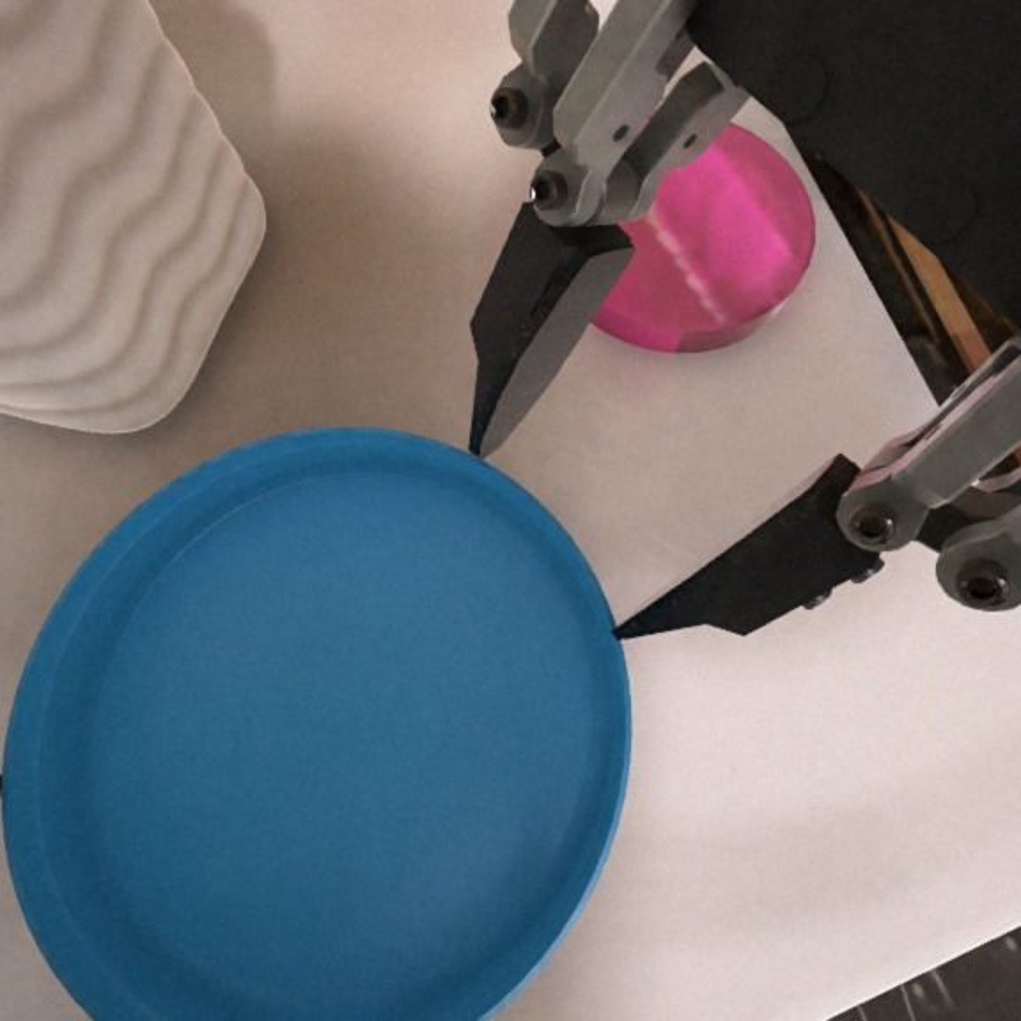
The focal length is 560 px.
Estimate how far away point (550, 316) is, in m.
0.10
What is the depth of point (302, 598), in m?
0.14
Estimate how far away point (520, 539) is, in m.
0.15
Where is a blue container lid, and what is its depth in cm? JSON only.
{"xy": [240, 796], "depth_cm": 13.1}
